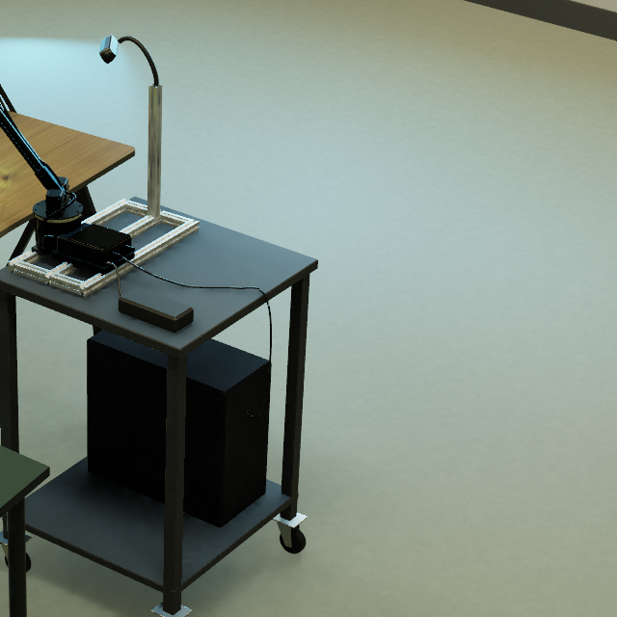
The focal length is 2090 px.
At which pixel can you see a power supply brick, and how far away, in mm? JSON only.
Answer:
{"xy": [151, 307], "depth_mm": 3947}

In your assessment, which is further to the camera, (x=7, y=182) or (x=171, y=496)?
(x=7, y=182)

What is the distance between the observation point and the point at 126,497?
4444mm

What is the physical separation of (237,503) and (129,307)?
0.62 metres

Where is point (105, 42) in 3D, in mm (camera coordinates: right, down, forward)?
(-405, -531, 4171)

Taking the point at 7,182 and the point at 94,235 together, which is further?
the point at 7,182

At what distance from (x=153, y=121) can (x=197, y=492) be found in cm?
77.6

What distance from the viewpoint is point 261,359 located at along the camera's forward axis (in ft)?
14.19

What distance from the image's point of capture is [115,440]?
443.2 centimetres

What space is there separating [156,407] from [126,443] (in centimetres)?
14.2

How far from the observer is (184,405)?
3978 mm

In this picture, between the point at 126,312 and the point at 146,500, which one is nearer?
the point at 126,312

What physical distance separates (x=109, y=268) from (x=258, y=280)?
29.9 cm

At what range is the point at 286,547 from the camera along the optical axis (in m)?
4.54

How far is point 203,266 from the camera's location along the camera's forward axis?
4.18 metres

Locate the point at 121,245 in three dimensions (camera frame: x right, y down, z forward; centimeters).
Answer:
(-36.6, -12.4, 409.1)

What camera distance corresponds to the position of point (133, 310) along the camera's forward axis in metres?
3.96

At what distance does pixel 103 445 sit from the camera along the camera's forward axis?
14.630 feet
